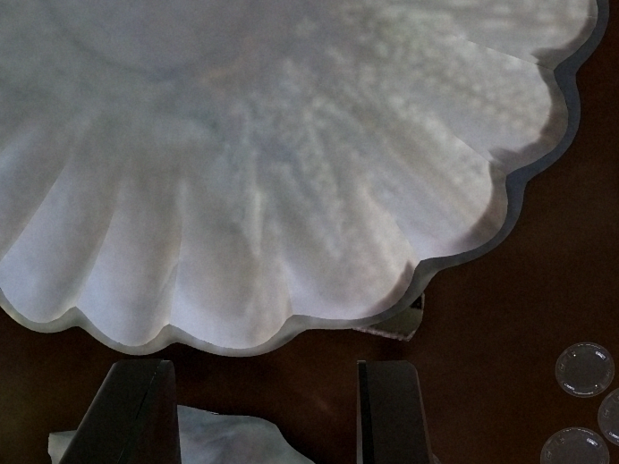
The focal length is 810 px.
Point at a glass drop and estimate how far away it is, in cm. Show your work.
Position in the image: (584, 360)
Endpoints: (555, 370), (614, 370)
Size in the image = 614 - 555 = 59 px
Real size: about 1.5 cm
Distance from the camera = focal length * real size / size in the image = 810 * 1.5 / 59 = 20.6 cm
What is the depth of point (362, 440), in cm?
8.0
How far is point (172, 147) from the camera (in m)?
0.183
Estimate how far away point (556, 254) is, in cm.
21.2
